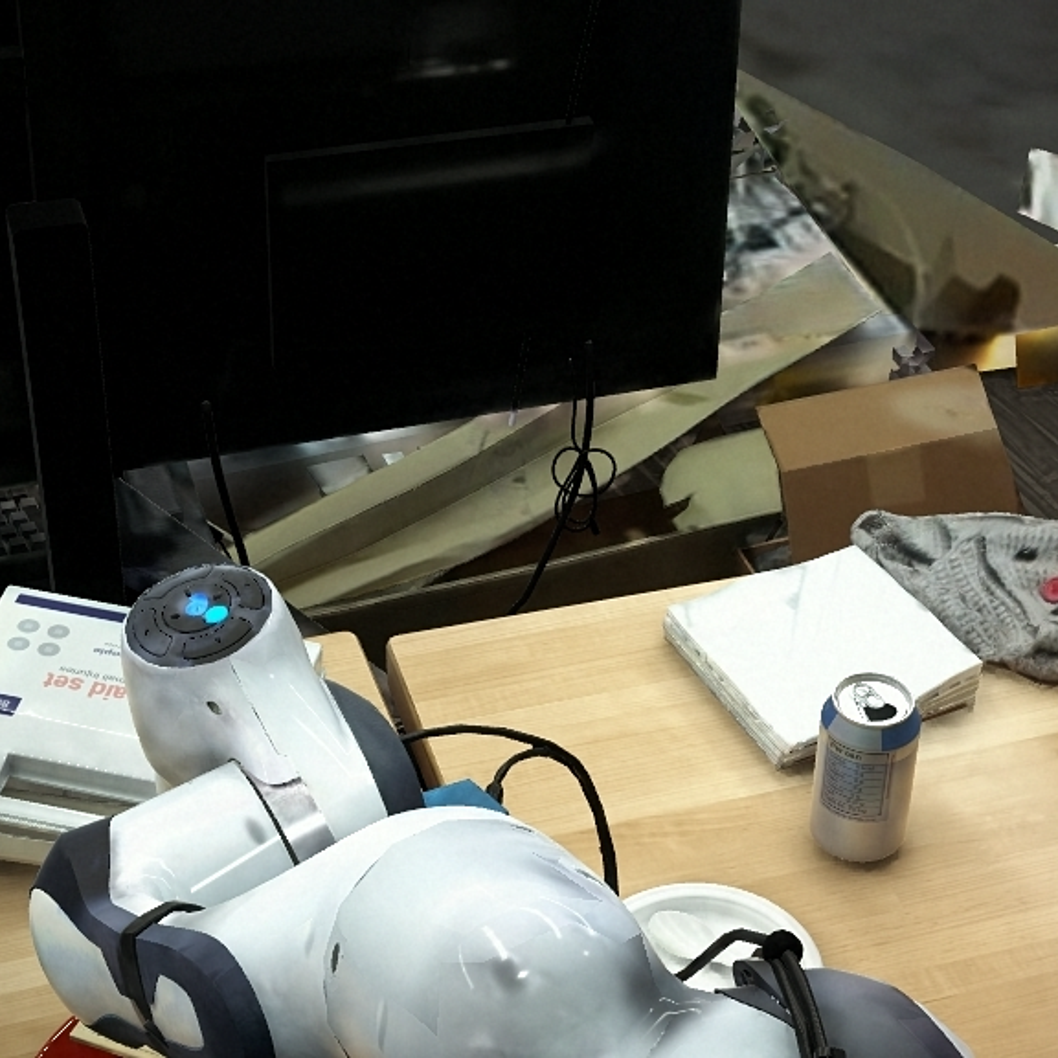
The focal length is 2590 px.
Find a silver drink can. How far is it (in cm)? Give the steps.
Location: (871, 777)
Edges: (851, 861), (877, 672)
Size in the image = √((877 − 851)² + (861 − 672)²) = 191 px
Actual size ≈ 12.9 cm
Distance from the camera = focal length × actual size / size in the image = 2590 × 12.9 / 191 = 174.9 cm
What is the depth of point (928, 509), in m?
3.268
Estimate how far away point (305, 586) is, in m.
3.273
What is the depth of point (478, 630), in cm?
191.0
